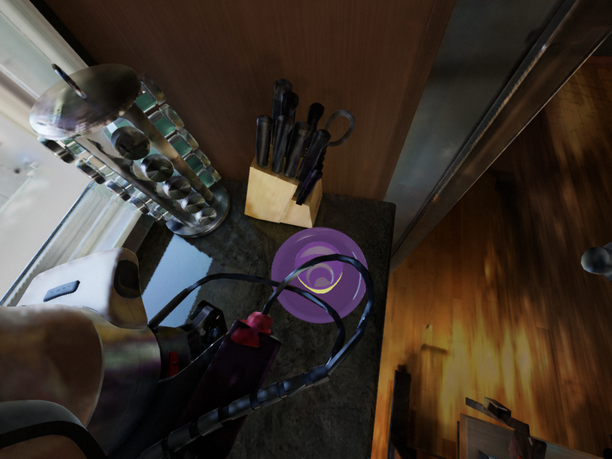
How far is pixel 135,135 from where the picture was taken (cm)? Looks like 33.6 cm.
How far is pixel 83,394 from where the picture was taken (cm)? Looks like 10.7 cm.
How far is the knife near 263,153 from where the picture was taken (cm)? Looks like 36.8 cm.
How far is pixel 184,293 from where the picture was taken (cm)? Looks like 18.9 cm.
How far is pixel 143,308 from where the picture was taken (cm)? Looks like 17.0 cm.
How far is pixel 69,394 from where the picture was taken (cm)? Looks like 10.1 cm.
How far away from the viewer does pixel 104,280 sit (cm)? Depth: 15.4 cm.
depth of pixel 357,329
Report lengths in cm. That's 14.3 cm.
